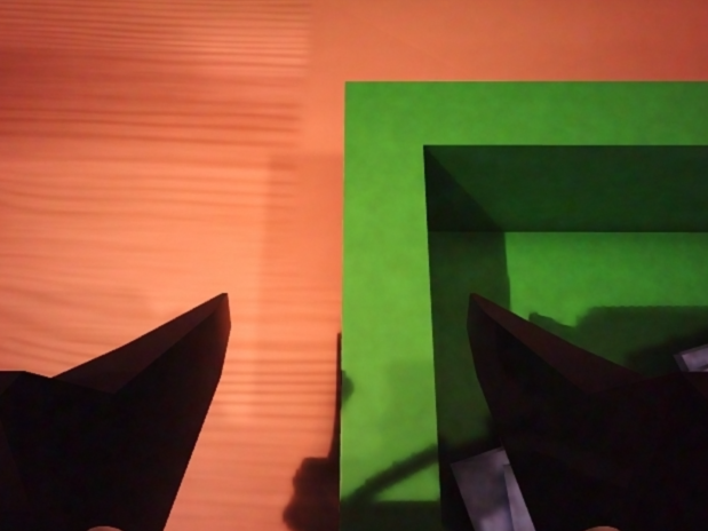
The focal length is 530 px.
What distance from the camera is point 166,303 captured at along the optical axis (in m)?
0.196

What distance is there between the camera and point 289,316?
19.4 cm

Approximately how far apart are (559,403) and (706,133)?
0.102 meters

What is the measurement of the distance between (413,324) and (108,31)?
0.687 ft

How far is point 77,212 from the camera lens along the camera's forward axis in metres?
0.209

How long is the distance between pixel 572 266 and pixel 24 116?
0.233 metres

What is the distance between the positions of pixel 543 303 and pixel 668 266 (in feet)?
0.163

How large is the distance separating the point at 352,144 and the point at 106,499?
0.338 feet

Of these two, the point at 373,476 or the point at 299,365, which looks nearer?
the point at 373,476

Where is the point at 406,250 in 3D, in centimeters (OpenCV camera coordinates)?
(1.3, -0.4, 13.6)

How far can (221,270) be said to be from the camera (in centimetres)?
20.1

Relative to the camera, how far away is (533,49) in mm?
238

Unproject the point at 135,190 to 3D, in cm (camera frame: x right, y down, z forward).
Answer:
(-8.8, -3.0, 21.3)

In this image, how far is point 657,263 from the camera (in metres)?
0.197

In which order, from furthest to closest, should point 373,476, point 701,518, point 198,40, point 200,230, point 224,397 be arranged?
1. point 198,40
2. point 200,230
3. point 224,397
4. point 373,476
5. point 701,518

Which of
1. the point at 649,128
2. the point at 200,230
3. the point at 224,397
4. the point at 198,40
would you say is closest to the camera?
the point at 649,128

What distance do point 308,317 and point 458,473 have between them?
74 mm

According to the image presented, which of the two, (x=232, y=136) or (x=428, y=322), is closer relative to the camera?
(x=428, y=322)

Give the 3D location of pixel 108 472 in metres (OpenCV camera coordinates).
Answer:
(-0.040, 0.033, 0.085)

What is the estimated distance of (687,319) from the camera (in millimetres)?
190

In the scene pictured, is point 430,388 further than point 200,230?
No

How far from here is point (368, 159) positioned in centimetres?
14.6

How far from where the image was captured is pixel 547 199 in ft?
0.582
